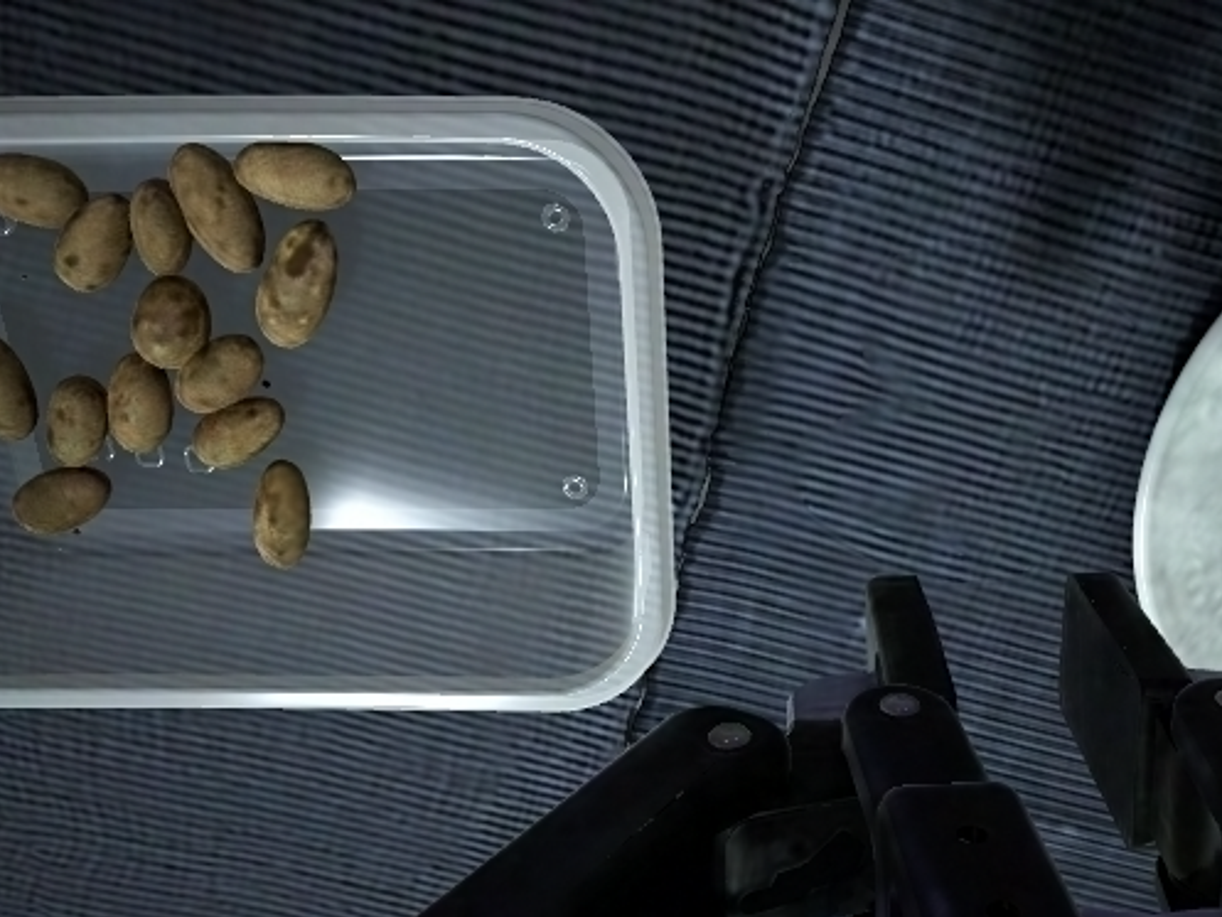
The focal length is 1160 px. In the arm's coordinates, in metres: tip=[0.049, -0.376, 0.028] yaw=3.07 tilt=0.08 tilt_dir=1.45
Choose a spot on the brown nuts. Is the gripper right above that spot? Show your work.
Brown nuts: at (1, 178)
Spot straight below the gripper: (925, 452)
Error right in the image ≈ -0.169 m
Error up in the image ≈ 0.059 m
Image right, in the arm's axes = (cos(yaw), sin(yaw)) = (cos(3.07), sin(3.07)) = (-0.997, 0.072)
Image up, in the arm's axes = (-sin(yaw), cos(yaw)) = (-0.072, -0.997)
Move = error right · image right + error up · image up = -0.169 · (-0.997, 0.072) + 0.059 · (-0.072, -0.997) = (0.164, -0.071) m
New position = tip + move = (0.049, -0.376) + (0.164, -0.071) = (0.213, -0.447) m
Length of the move = √(0.164² + (-0.071)²) = 0.179 m
Lined up (within 0.02 m)? 0.179 ≥ 0.02, so no
